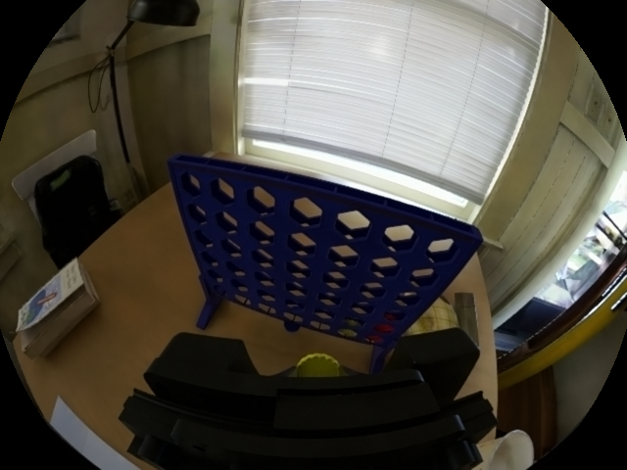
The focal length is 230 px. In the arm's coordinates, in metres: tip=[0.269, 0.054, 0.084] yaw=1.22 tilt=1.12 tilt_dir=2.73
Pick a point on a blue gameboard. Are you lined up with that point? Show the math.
Blue gameboard: at (371, 203)
Going straight down, the gripper lands at: (300, 395)
Error right in the image: about 0.024 m
Error up in the image: about 0.077 m
Image right, in the arm's axes = (cos(yaw), sin(yaw)) = (cos(1.22), sin(1.22)) = (0.344, 0.939)
Image up, in the arm's axes = (-sin(yaw), cos(yaw)) = (-0.939, 0.344)
Move = error right * image right + error up * image up = 0.024 * (0.344, 0.939) + 0.077 * (-0.939, 0.344) = (-0.064, 0.049) m
Target = tip + move = (0.269, 0.054) + (-0.064, 0.049) = (0.205, 0.103) m
Length of the move = sqrt((-0.064)^2 + 0.049^2) = 0.081 m
Lined up (within 0.02 m)? 0.081 >= 0.02, so no
